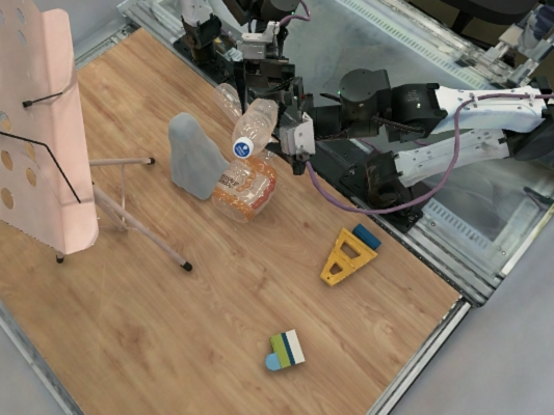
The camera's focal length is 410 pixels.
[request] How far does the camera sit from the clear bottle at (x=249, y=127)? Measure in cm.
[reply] 66.7 centimeters
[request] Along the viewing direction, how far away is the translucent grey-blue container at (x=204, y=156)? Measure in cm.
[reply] 88.8 centimeters
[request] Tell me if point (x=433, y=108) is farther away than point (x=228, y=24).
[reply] no
